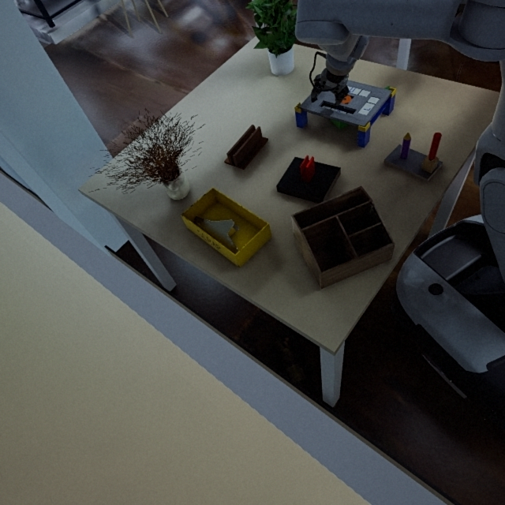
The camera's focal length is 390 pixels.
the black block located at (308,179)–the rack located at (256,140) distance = 27.4 centimetres
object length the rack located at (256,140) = 15.6 centimetres
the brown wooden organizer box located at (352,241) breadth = 21.4 centimetres
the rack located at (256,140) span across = 7.5 centimetres
